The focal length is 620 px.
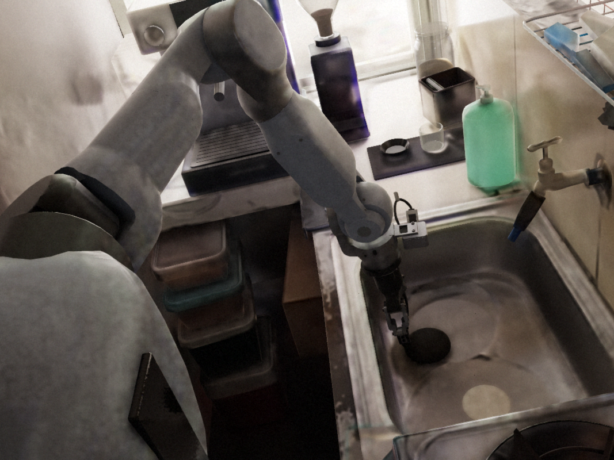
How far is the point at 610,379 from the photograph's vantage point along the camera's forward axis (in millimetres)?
916

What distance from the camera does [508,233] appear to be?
4.023ft

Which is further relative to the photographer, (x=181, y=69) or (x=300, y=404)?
(x=300, y=404)

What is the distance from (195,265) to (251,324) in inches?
8.97

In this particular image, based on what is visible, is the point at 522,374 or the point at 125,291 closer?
the point at 125,291

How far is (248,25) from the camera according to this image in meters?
0.756

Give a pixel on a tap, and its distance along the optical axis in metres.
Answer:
(604, 176), 0.874 metres

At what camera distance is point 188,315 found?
5.315 feet

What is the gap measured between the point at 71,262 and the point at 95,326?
7.5cm

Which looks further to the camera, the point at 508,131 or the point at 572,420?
the point at 508,131

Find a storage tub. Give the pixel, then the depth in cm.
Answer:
[209,341], 163.9 cm

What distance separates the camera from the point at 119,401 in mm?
400

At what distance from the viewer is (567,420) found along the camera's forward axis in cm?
70.6

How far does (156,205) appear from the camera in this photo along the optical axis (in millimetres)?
630

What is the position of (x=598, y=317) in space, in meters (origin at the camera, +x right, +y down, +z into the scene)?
(0.463, 0.139, 0.969)

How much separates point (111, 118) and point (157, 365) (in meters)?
0.326

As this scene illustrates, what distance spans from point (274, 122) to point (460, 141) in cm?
76.3

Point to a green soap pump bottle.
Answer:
(482, 125)

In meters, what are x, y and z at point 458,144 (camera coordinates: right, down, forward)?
(0.366, -0.206, 1.476)

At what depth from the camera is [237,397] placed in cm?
177.1
